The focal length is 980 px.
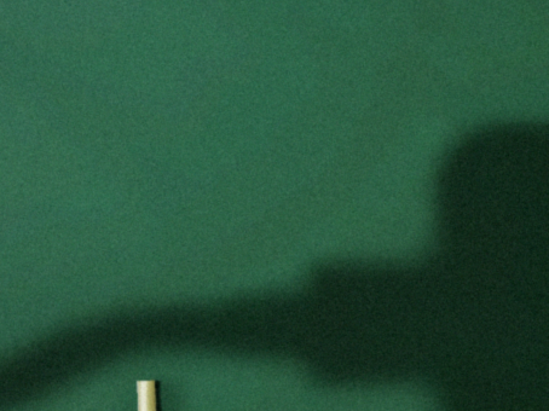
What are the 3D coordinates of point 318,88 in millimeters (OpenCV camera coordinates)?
(5, -14, 117)

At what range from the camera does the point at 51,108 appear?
11.3cm

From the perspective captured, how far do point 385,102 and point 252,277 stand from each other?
0.03 metres

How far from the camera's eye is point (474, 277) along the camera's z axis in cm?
11.5

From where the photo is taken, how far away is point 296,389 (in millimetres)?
111

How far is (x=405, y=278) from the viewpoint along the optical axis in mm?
114

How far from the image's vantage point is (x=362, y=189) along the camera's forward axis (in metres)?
0.12

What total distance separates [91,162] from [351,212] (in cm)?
3.1

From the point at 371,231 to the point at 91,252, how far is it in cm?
3.2

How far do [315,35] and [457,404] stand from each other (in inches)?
1.80

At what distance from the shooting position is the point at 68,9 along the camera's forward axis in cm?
11.5

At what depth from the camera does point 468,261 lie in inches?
4.54

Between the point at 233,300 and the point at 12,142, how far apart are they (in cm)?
3.2

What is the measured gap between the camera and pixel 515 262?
0.381 ft

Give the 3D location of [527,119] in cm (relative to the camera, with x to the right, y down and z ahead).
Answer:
(3.0, -1.0, 11.9)

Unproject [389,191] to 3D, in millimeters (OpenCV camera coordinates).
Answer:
(13, -2, 116)

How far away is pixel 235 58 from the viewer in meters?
0.12
